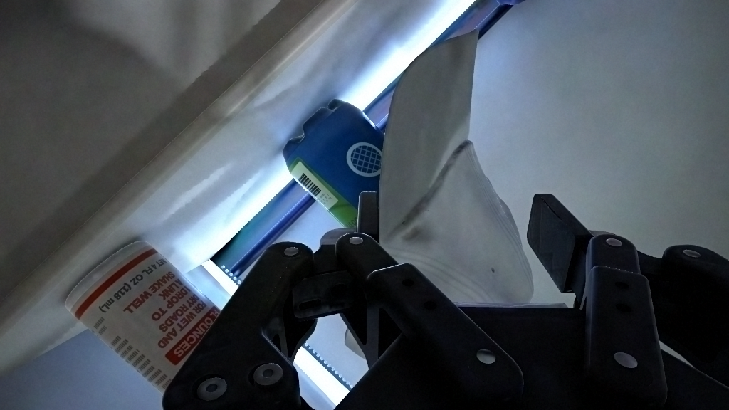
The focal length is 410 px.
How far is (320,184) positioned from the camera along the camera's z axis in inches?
11.84

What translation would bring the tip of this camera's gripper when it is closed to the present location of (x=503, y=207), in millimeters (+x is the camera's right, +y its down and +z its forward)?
(78, 0, 166)

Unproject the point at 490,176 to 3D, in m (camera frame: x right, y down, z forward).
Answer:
(0.191, -0.043, 0.626)

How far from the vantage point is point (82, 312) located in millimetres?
171

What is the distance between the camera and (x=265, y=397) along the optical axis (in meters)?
0.072

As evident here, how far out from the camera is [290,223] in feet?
1.911

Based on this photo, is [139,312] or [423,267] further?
[423,267]

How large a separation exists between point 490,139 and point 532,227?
0.491 metres

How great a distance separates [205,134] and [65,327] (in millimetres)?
151

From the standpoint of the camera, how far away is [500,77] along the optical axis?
24.69 inches

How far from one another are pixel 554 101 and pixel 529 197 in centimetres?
15.4

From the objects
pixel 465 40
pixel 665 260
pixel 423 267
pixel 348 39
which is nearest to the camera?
pixel 665 260

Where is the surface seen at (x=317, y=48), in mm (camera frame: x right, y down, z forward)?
(-20, -66, 174)

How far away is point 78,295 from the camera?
0.169 metres

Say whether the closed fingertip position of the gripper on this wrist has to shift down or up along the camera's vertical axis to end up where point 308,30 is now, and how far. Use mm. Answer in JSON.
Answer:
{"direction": "up", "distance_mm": 69}

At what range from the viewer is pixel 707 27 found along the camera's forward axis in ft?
2.207

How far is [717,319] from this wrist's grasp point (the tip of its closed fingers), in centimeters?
8.9

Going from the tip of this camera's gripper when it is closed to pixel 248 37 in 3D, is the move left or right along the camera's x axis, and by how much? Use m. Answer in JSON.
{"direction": "left", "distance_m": 0.085}

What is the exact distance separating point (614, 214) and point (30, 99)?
0.722 metres

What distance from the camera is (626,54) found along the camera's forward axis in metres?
0.654

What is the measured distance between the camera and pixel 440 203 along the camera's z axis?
0.253 meters

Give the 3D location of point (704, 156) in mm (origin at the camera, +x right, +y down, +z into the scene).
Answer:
(555, -80, 674)

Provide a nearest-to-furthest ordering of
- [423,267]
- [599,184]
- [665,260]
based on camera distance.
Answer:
[665,260], [423,267], [599,184]

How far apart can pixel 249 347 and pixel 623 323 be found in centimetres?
7.5

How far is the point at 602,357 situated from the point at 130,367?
11.72 inches

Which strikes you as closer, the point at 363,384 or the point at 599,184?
the point at 363,384

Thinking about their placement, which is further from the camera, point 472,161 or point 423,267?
point 472,161
